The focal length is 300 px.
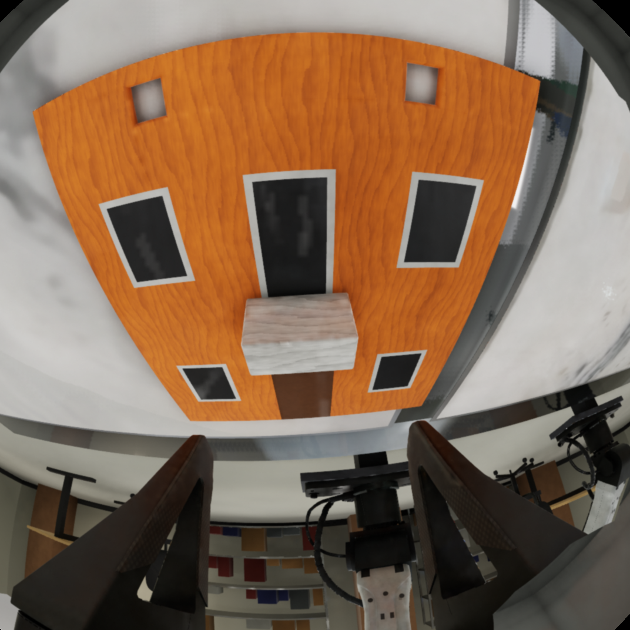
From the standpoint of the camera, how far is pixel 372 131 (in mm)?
85

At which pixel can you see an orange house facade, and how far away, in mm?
(307, 282), 129 mm

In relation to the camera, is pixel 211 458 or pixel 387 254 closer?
pixel 211 458

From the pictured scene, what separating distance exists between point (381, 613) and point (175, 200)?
1.236 ft

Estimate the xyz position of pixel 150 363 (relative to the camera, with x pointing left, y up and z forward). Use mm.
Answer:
(100, -29, 161)

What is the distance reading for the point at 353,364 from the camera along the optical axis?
0.127 metres

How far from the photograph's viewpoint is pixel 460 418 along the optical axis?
27.3cm

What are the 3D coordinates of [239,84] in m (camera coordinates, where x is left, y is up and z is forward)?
(0.023, 0.071, 0.070)

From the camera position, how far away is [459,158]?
0.091m

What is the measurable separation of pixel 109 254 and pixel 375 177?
0.113m

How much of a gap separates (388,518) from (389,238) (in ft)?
1.187

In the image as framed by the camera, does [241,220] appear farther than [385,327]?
No

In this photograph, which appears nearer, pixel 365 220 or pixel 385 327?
pixel 365 220

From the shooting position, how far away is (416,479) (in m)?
0.086

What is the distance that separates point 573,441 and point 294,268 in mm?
621

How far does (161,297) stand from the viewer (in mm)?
126

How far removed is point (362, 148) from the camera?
0.089 meters

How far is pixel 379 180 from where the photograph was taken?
98mm
